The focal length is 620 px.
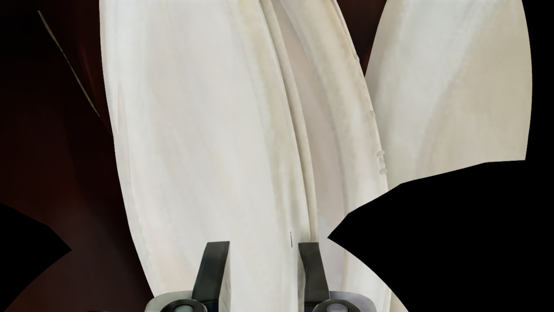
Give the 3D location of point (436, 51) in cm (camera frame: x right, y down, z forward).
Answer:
(5.7, -3.7, 22.2)

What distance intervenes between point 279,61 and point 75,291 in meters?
0.31

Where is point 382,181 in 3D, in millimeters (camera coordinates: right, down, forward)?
(35, 8, 204)

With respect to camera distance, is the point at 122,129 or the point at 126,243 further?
the point at 126,243

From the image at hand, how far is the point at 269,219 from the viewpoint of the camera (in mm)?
247

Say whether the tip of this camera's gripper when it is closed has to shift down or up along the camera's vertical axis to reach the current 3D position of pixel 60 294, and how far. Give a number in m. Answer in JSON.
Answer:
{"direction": "down", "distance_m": 0.060}

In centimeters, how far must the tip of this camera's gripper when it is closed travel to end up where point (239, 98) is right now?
8.5

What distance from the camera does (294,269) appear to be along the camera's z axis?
196 mm

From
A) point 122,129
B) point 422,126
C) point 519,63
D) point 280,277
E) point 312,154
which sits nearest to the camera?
point 519,63

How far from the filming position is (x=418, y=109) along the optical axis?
237 mm

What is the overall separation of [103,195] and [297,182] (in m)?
0.32

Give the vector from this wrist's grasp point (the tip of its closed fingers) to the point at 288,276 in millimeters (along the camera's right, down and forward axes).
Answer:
(8, 4, 8)

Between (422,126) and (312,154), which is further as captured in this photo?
(312,154)

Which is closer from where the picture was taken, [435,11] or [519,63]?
[519,63]

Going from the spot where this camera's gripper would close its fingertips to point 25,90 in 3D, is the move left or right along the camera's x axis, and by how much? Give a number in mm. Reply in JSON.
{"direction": "left", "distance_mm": 197}

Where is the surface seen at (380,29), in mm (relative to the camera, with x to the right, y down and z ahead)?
(40, -49, 237)

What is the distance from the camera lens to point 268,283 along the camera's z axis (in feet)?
0.86

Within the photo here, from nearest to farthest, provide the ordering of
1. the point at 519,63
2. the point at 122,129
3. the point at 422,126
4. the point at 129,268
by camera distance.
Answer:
the point at 519,63, the point at 422,126, the point at 122,129, the point at 129,268

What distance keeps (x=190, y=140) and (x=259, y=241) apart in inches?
3.10

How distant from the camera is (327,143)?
0.26 m

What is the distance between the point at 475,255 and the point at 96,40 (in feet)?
1.54

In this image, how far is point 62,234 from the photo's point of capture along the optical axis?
0.45 m

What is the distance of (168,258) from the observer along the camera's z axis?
381mm

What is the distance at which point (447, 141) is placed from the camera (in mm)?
227

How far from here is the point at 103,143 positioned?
494 millimetres

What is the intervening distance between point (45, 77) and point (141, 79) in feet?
0.56

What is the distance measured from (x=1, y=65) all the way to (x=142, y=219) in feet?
0.66
